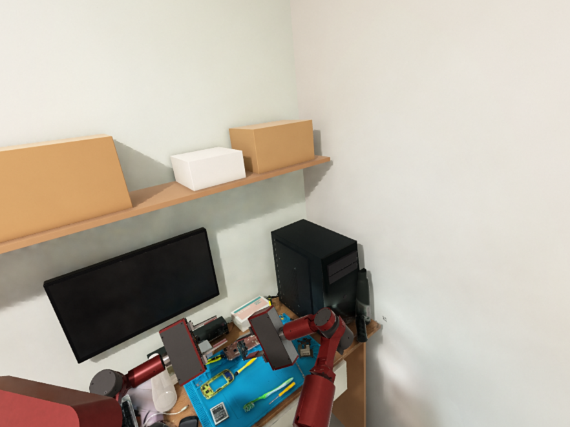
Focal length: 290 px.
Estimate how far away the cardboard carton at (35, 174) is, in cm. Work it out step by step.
True size ≈ 20.1 cm
Endpoints: (27, 143), (50, 229)
Size in pixels = sqrt((50 - 27)^2 + (229 - 143)^2) = 89 px
Distance = focal length * true size / size in pixels = 290 * 20.1 / 89 = 65.5 cm
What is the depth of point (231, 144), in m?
1.110
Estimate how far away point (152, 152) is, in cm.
94.9
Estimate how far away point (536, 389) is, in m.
0.795
